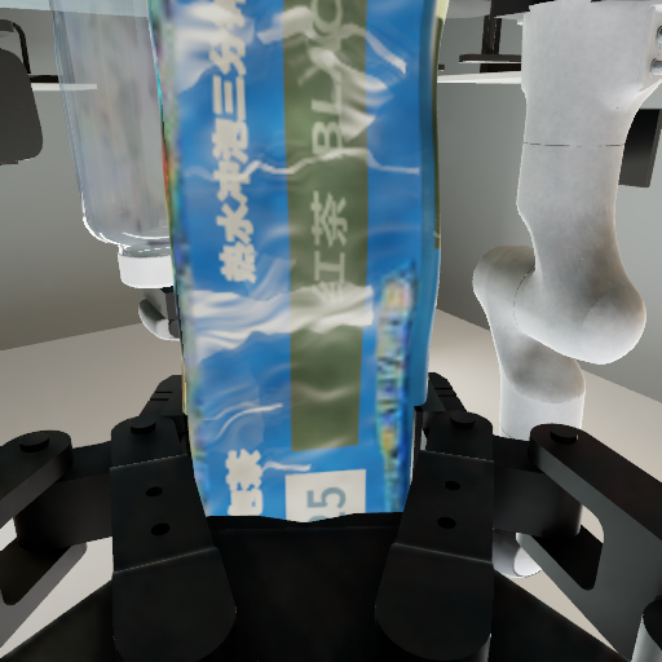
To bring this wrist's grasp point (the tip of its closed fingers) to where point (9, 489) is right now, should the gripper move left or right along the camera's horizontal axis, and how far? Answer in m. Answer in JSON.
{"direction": "left", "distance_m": 0.045}

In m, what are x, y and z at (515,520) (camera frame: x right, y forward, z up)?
(0.036, 0.110, -0.037)

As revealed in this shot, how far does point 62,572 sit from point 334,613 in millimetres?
63

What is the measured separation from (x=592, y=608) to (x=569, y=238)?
1.995ft

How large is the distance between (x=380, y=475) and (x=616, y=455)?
48mm

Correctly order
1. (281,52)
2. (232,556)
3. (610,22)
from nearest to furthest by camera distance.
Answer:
(232,556)
(281,52)
(610,22)

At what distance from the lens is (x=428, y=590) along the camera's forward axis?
0.200 feet

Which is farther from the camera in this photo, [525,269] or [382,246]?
[525,269]

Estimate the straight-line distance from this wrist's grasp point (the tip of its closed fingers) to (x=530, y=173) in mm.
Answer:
590

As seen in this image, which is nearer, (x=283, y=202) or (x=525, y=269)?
(x=283, y=202)

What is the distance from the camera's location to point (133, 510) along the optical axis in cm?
7.8

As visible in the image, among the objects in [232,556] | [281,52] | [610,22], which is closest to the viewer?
[232,556]

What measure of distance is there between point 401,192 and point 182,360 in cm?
5.5

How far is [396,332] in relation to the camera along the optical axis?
116 mm

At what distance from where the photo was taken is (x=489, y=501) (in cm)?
8.0

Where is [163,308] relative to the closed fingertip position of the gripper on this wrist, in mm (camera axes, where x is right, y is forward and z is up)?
(-142, 347, 38)

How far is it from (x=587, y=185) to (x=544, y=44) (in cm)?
15.6

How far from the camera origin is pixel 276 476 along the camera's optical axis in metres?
0.12

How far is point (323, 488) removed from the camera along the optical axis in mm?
126

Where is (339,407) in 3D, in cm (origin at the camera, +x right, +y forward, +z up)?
(0.2, 12.0, -1.6)

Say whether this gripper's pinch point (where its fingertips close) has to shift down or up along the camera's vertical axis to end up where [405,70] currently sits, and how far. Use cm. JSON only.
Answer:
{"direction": "up", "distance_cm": 6.5}

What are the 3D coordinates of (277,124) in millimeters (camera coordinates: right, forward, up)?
(-10, 103, 38)

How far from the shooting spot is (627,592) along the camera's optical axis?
0.09 m

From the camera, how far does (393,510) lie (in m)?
0.13

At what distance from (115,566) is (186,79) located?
0.08m

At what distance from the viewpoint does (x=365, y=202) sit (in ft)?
0.35
